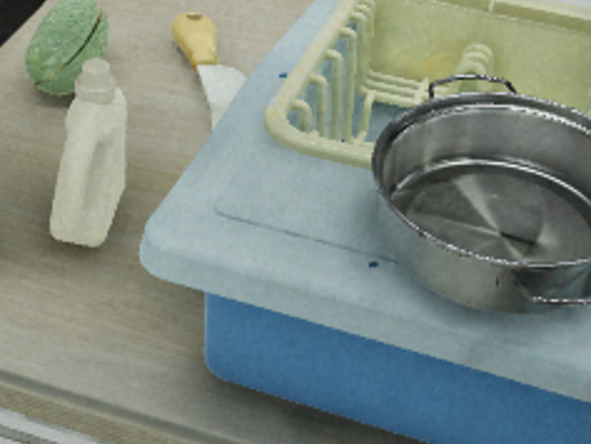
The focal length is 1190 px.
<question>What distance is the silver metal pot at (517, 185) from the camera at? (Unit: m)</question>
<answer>Approximately 0.466 metres</answer>
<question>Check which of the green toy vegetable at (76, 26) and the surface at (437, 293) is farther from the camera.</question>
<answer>The green toy vegetable at (76, 26)</answer>
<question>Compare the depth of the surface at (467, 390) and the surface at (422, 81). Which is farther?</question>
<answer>The surface at (422, 81)</answer>
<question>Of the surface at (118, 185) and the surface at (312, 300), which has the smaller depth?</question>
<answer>The surface at (312, 300)</answer>
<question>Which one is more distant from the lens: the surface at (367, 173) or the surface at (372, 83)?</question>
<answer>The surface at (372, 83)</answer>
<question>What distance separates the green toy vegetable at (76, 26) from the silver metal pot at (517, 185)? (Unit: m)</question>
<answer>Approximately 0.304 metres</answer>
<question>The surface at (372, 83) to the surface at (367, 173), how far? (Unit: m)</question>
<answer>Approximately 0.146 metres</answer>
